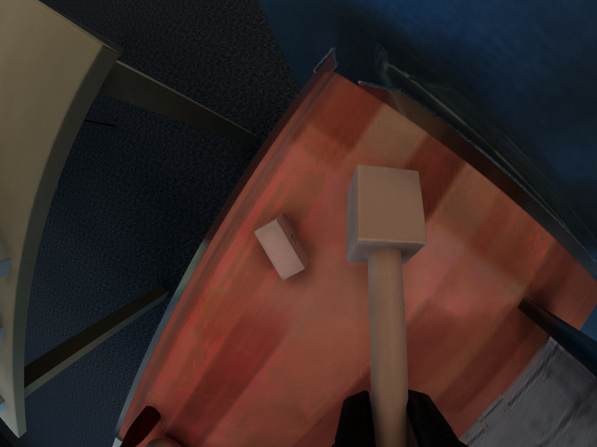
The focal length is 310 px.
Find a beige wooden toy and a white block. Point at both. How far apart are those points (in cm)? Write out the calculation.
Beige wooden toy: at (383, 198), depth: about 11.7 cm
White block: at (285, 259), depth: about 15.4 cm
Offset across the image: about 5.1 cm
Depth offset = 15.4 - 11.7 = 3.7 cm
Distance = sqrt(offset across the image^2 + depth offset^2) = sqrt(5.1^2 + 3.7^2) = 6.3 cm
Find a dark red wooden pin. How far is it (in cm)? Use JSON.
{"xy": [148, 418], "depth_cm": 18.4}
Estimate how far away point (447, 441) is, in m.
0.072
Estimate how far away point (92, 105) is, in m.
0.685
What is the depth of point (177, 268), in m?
0.731
